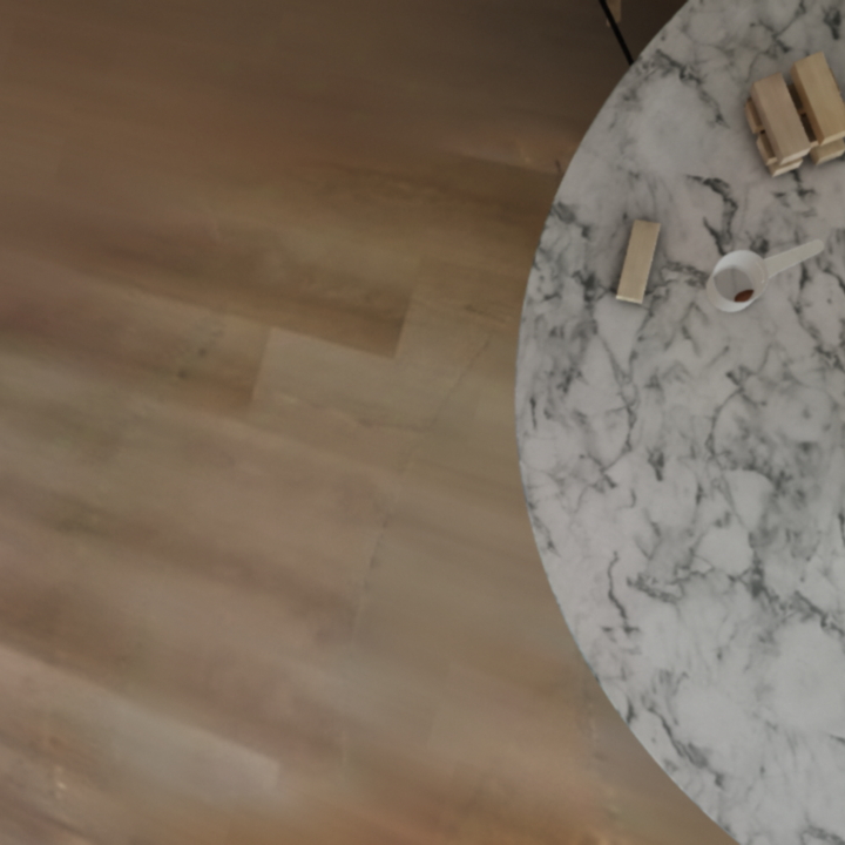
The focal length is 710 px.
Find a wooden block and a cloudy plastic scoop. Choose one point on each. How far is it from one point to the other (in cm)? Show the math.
Wooden block: pixel (769, 108), depth ≈ 62.8 cm
Cloudy plastic scoop: pixel (724, 291), depth ≈ 67.5 cm
Difference in the image plane ≈ 15.4 cm
Depth difference = 67.5 - 62.8 = 4.7 cm
Total distance = √(difference in the image plane² + depth difference²) = √(15.4² + 4.7²) = 16.1 cm
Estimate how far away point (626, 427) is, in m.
0.69
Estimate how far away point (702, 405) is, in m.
0.68
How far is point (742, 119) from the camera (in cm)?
67.8
